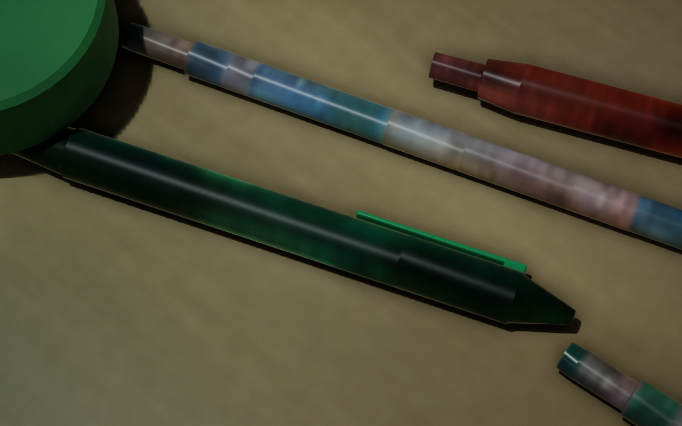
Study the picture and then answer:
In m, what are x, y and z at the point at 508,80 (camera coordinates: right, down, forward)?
(0.038, -0.030, 0.396)

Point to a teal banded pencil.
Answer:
(655, 402)

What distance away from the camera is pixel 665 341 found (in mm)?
381

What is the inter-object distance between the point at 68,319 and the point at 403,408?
7.7cm

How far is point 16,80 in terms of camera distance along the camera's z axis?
0.373 metres

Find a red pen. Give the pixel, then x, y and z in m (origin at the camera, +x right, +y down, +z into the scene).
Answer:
(533, 99), at (0.044, -0.026, 0.395)

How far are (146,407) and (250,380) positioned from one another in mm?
23

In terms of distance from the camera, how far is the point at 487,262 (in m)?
0.379

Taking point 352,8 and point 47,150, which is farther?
point 352,8

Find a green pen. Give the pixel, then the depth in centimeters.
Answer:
(422, 263), 37.7 centimeters

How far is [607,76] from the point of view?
0.408 m

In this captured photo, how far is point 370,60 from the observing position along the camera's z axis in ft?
1.348

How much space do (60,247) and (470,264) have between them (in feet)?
0.306

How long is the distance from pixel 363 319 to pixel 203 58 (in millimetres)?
73

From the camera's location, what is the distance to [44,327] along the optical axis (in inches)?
15.13

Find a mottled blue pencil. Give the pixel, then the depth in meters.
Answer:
(507,169), 0.390 meters

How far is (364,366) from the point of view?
0.380m

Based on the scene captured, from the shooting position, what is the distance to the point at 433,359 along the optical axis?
1.247ft

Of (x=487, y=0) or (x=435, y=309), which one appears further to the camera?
(x=487, y=0)

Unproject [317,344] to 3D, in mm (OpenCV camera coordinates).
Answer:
(-5, 29, 382)
